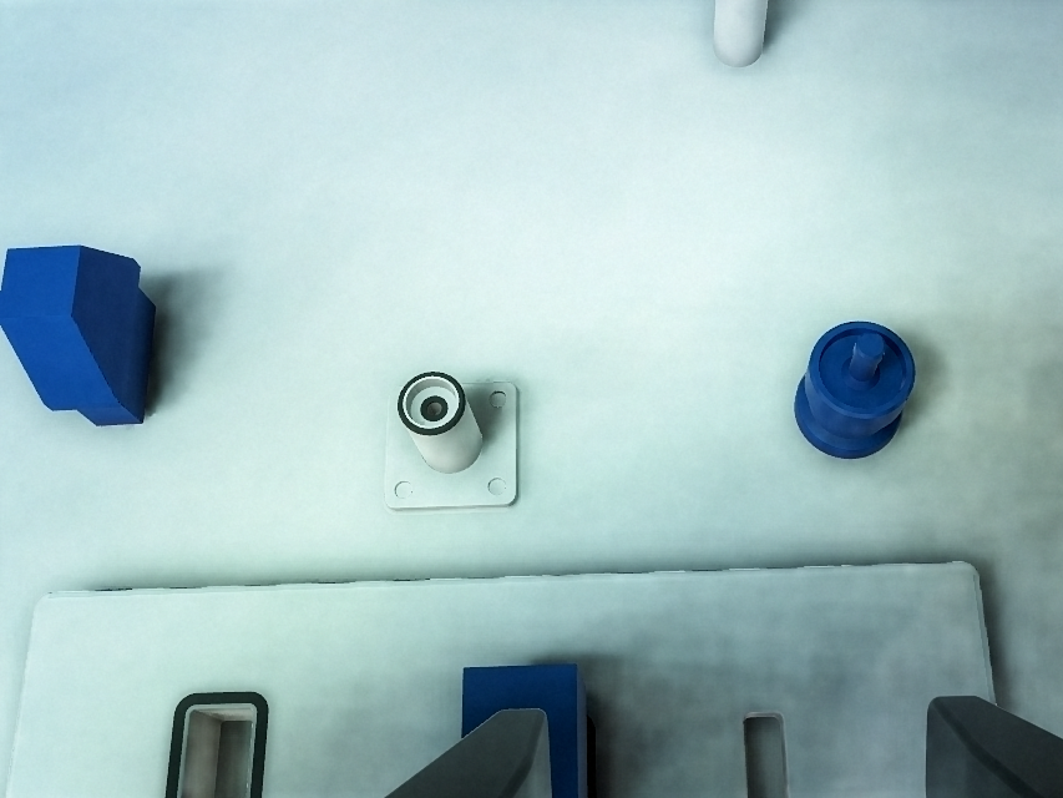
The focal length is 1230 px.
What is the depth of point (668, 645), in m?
0.148
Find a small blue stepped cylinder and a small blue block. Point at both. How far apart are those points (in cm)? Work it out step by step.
Small blue stepped cylinder: at (829, 410), depth ≈ 15.4 cm
Small blue block: at (87, 326), depth ≈ 15.1 cm
Gap across the image ≈ 9.2 cm
Depth gap = 15.4 - 15.1 = 0.3 cm
Total distance = √(gap across the image² + depth gap²) = √(9.2² + 0.3²) = 9.2 cm
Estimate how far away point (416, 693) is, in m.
0.147
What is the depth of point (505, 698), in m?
0.130
